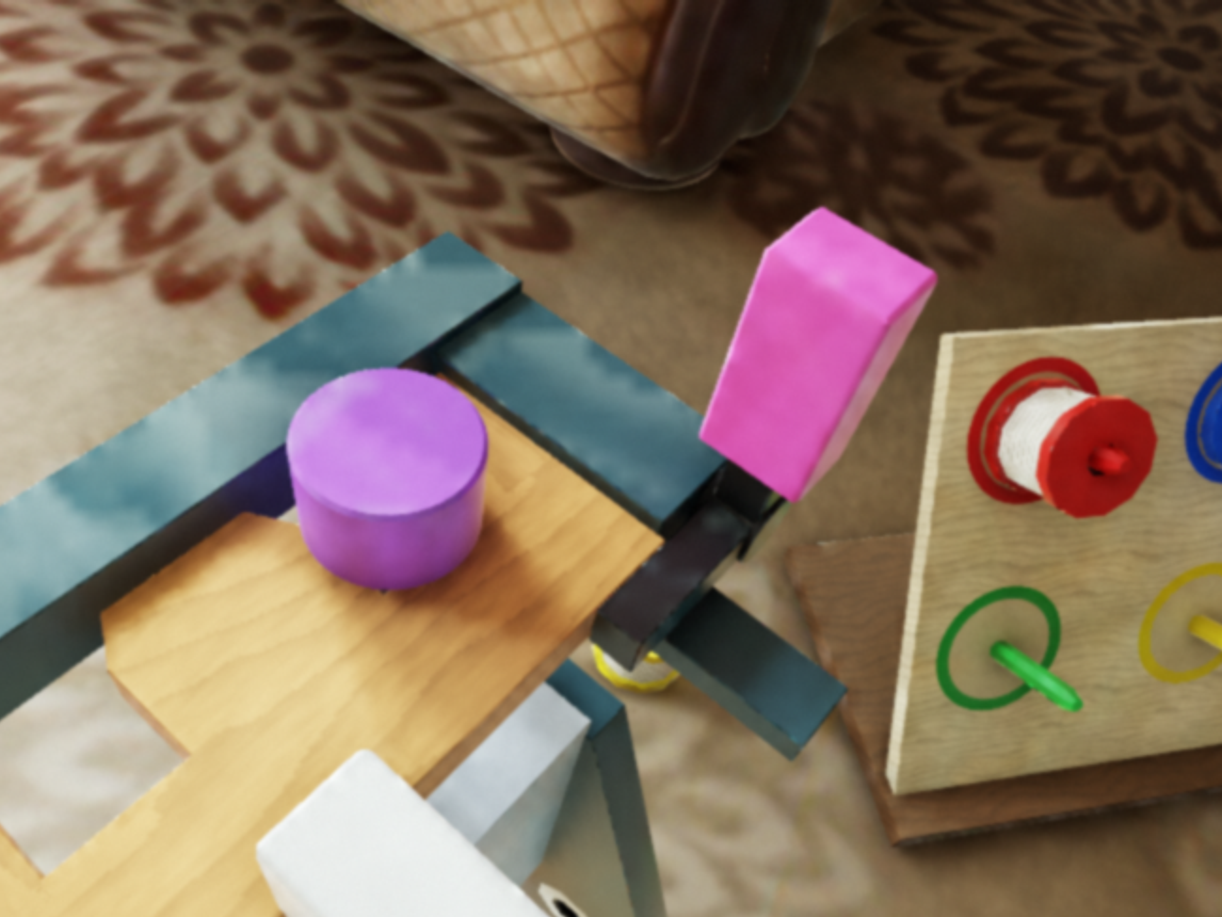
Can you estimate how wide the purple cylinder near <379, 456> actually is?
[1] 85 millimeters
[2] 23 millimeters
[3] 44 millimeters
2
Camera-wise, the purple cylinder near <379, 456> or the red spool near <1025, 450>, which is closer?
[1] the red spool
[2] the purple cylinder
2
